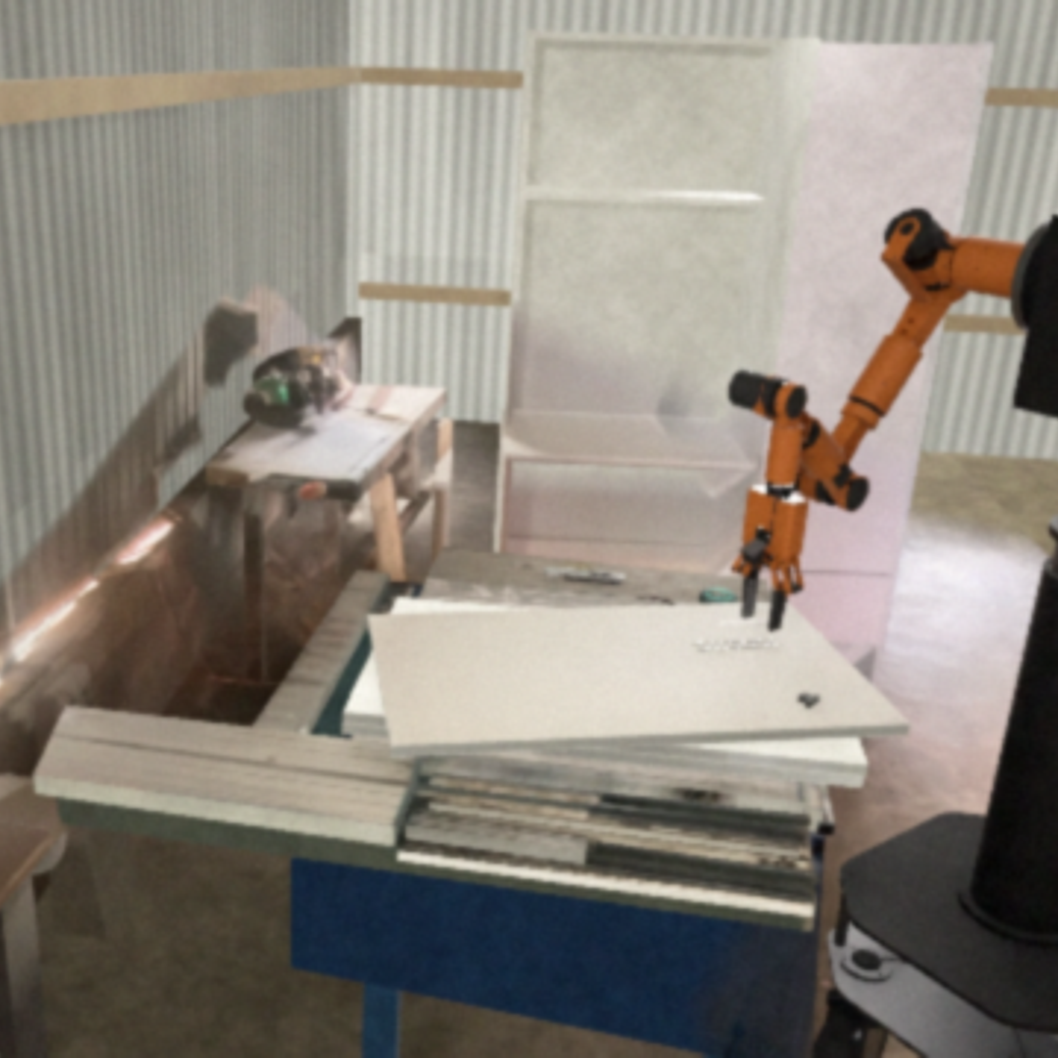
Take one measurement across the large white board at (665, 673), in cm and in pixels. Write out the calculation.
Physical size ≈ 71.1 cm
Endpoints: (379, 686), (852, 665)
Apparent size = √((852 − 379)² + (686 − 665)²) = 473 px
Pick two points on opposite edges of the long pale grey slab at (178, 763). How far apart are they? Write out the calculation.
Physical size ≈ 49.5 cm
Endpoints: (47, 745), (411, 797)
Apparent size = √((411 − 47)² + (797 − 745)²) = 368 px
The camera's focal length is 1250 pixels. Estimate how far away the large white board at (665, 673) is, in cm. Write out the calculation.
Distance = focal length × physical size ÷ apparent size = 1250 × 71.1 ÷ 473 = 187.9 cm
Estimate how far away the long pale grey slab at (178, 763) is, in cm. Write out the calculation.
Distance = focal length × physical size ÷ apparent size = 1250 × 49.5 ÷ 368 = 168.1 cm
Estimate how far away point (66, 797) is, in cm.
159.9
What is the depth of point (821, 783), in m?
1.66
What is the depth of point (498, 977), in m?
1.73
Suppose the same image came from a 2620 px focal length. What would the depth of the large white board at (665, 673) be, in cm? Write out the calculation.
Distance = focal length × physical size ÷ apparent size = 2620 × 71.1 ÷ 473 = 393.8 cm
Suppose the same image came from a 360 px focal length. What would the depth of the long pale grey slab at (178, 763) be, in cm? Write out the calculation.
Distance = focal length × physical size ÷ apparent size = 360 × 49.5 ÷ 368 = 48.4 cm
